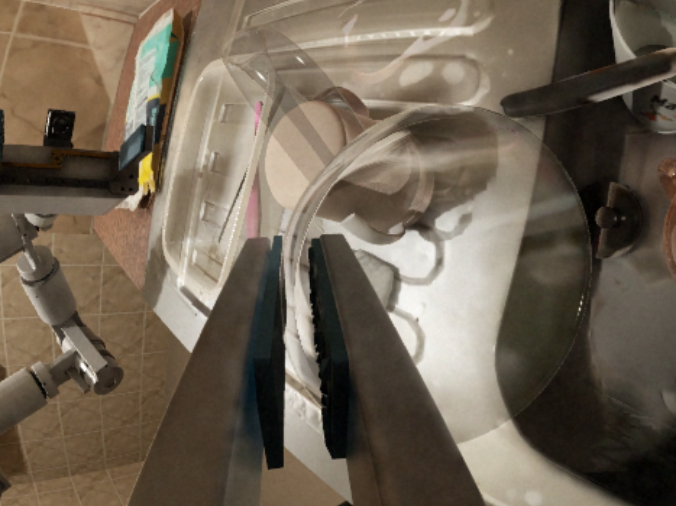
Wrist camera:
Relative to the jaws, the side-to-side position of the black handled utensil is 16.1 cm to the right.
Relative to the camera, the black handled utensil sits at a depth of 15.5 cm.
In the wrist camera image, pointing straight at the black handled utensil requires the gripper to move up.
